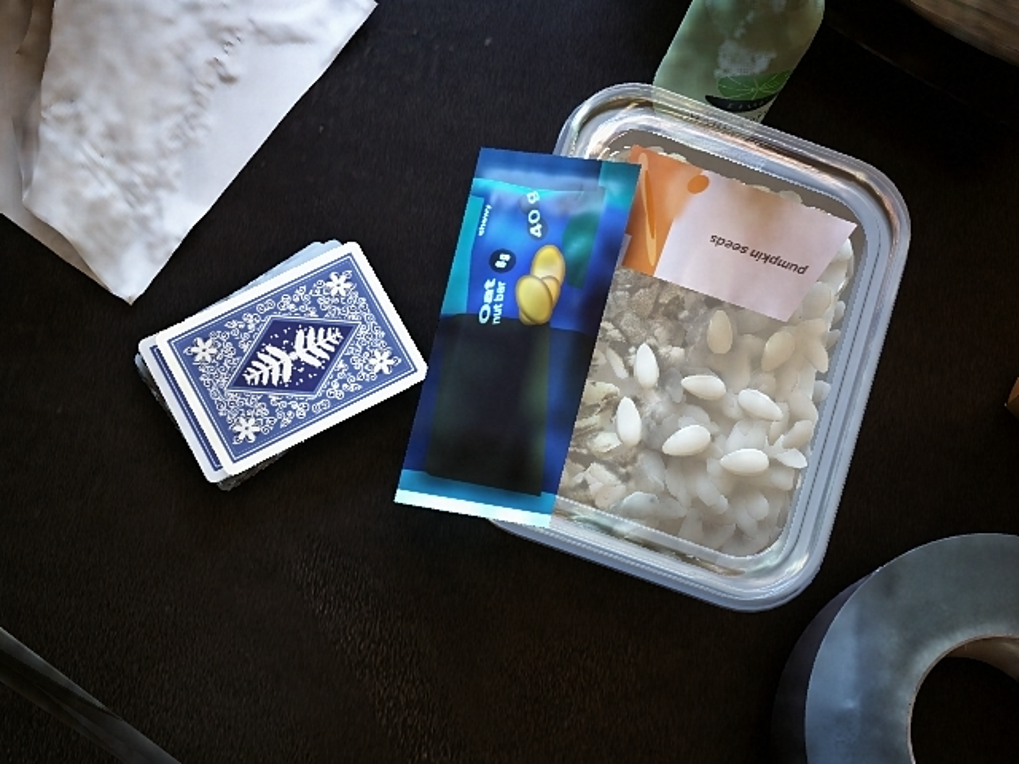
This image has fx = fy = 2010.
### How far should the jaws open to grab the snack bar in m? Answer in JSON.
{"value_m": 0.058}

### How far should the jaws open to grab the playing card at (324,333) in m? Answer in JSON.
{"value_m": 0.062}

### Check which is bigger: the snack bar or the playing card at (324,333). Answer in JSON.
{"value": "snack bar"}

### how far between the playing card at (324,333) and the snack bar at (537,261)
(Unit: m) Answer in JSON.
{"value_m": 0.099}

